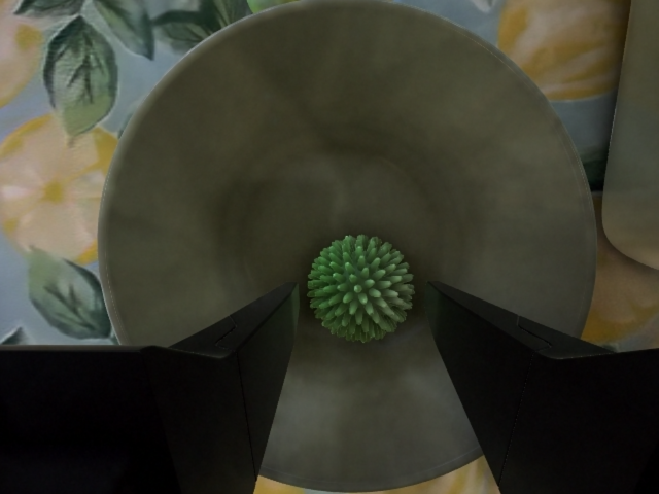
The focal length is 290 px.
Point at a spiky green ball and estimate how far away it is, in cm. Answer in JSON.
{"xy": [367, 308], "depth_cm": 10.5}
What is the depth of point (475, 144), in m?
0.11
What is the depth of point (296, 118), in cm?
12.9
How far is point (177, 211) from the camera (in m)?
0.11
